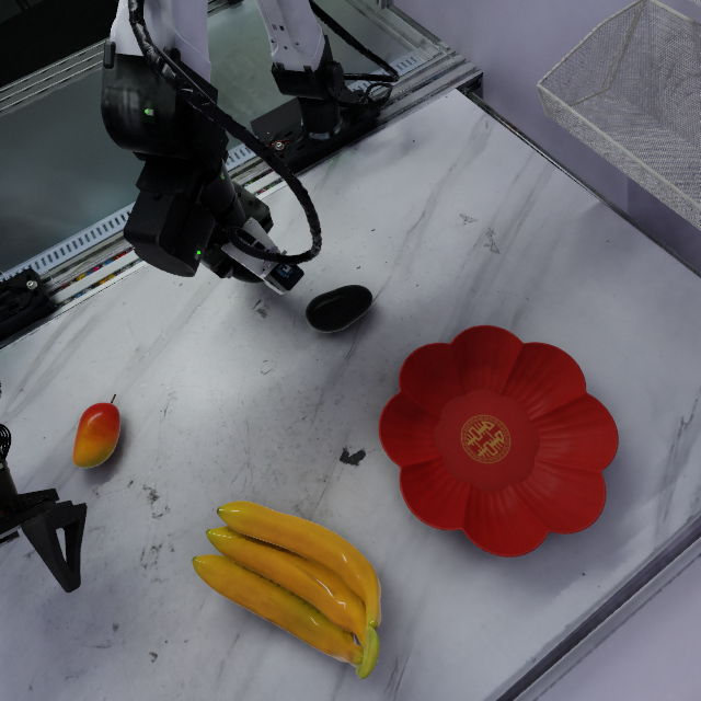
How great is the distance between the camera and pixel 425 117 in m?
0.75

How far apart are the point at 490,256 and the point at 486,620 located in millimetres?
457

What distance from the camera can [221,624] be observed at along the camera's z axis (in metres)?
0.47

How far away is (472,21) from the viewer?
74.3 cm

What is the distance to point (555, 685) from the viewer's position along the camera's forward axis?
43.3cm

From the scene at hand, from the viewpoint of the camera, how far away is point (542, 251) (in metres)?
0.62

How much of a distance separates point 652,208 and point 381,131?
17.40 inches

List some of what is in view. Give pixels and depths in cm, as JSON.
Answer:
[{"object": "red flower-shaped fruit bowl", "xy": [518, 436], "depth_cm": 51.9}, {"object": "white mesh rack", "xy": [598, 95], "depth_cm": 57.0}, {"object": "red orange fake fruit", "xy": [96, 426], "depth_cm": 52.9}]

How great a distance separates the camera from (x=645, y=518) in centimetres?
47.5

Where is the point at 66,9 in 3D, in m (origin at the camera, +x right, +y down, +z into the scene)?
(-0.991, -1.189, 1.503)

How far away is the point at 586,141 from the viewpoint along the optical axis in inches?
20.73

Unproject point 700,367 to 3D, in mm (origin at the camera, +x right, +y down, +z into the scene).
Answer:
(434, 21, 535)

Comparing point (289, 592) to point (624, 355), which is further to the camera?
point (624, 355)

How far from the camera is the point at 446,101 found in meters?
0.76

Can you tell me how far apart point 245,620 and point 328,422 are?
9.23 inches

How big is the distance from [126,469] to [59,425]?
12.2cm

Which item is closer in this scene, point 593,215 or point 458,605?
point 458,605
